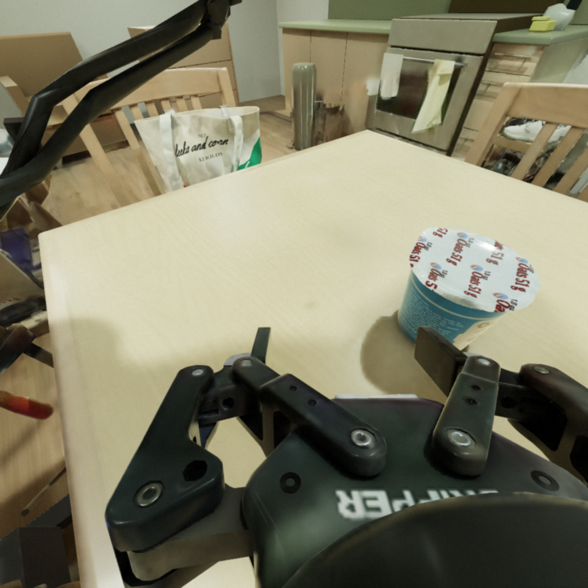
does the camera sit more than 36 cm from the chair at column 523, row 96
Yes
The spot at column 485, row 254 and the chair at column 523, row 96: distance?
61.4 cm
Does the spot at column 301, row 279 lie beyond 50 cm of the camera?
No
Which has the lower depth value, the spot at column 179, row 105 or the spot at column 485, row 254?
The spot at column 485, row 254
